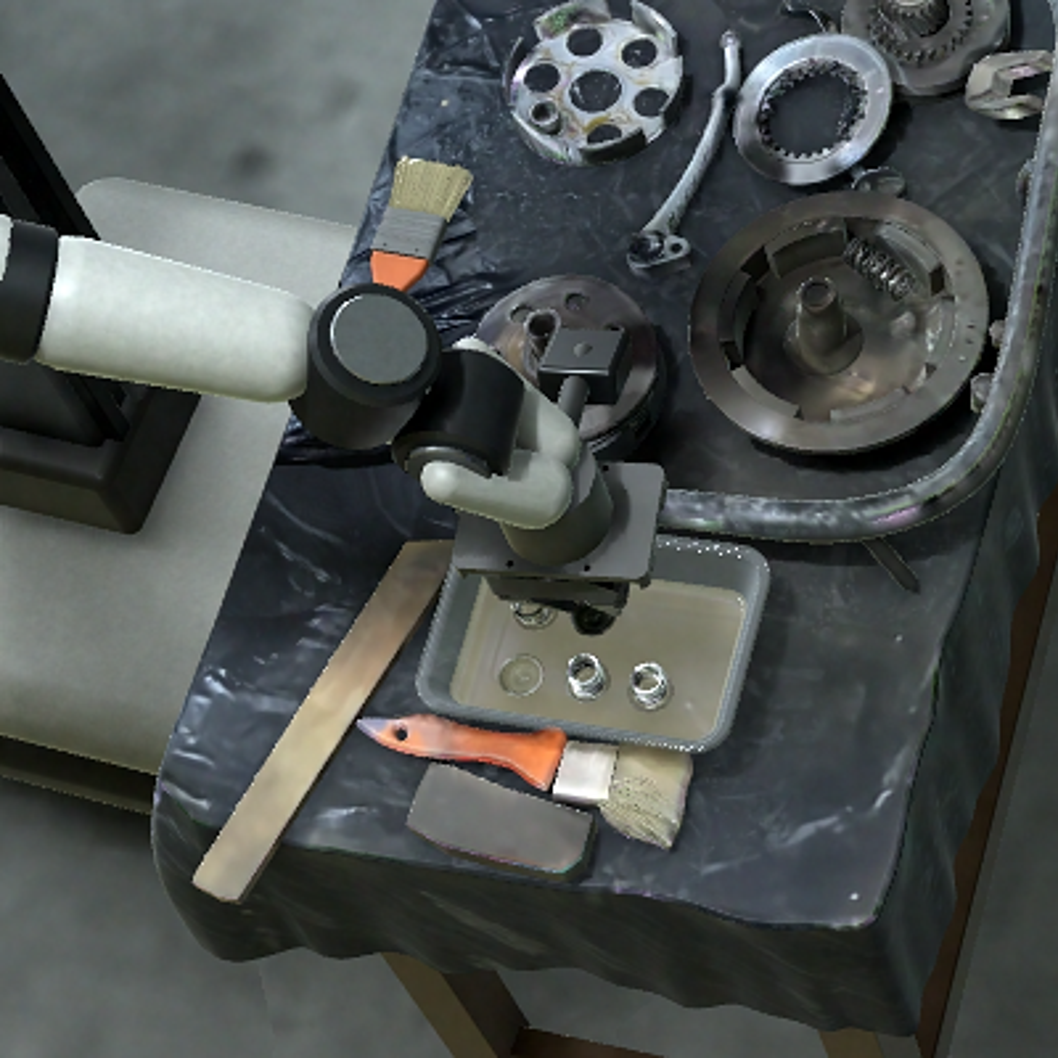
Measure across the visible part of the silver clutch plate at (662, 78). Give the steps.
Actual span ≈ 11.0 cm
Edges: (500, 83), (681, 83)
Span in the image = 681 − 500 = 181 px
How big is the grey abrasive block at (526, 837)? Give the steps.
Actual span ≈ 10.0 cm
Edges: (415, 798), (589, 859)
Span in the image = √((589 − 415)² + (859 − 798)²) = 184 px
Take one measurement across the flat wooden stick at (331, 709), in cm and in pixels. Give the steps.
Actual span ≈ 23.1 cm
Edges: (213, 896), (441, 539)
Span in the image = √((441 − 213)² + (896 − 539)²) = 424 px
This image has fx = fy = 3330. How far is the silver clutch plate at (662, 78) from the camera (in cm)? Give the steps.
Distance = focal length × actual span ÷ span in the image = 3330 × 11.0 ÷ 181 = 202.4 cm
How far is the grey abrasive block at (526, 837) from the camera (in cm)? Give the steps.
Distance = focal length × actual span ÷ span in the image = 3330 × 10.0 ÷ 184 = 181.0 cm
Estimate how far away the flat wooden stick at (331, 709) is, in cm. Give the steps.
Distance = focal length × actual span ÷ span in the image = 3330 × 23.1 ÷ 424 = 181.4 cm
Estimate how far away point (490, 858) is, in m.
1.730
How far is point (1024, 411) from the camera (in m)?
1.788
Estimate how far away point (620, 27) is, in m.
1.985
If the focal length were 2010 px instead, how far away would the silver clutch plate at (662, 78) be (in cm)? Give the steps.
Distance = focal length × actual span ÷ span in the image = 2010 × 11.0 ÷ 181 = 122.2 cm
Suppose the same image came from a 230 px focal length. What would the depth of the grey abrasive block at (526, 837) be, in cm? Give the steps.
Distance = focal length × actual span ÷ span in the image = 230 × 10.0 ÷ 184 = 12.5 cm
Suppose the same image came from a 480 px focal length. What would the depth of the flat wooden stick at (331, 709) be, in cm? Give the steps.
Distance = focal length × actual span ÷ span in the image = 480 × 23.1 ÷ 424 = 26.2 cm
